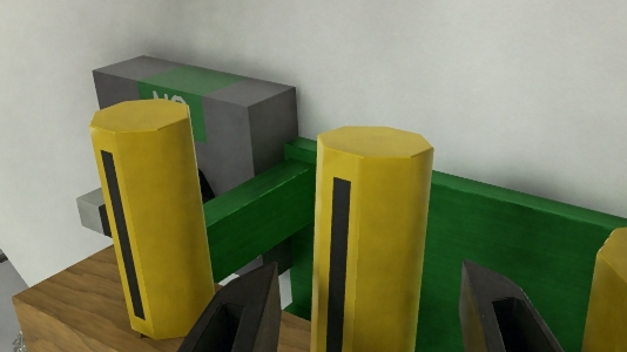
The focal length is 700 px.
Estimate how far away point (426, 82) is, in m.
0.187
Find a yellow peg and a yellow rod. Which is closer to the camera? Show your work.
Yellow peg: pixel (385, 252), depth: about 10.1 cm
Yellow rod: pixel (166, 306), depth: about 13.0 cm
Depths: 10.1 < 13.0
Answer: yellow peg
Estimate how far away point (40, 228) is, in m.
0.340
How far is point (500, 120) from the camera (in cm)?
17.9
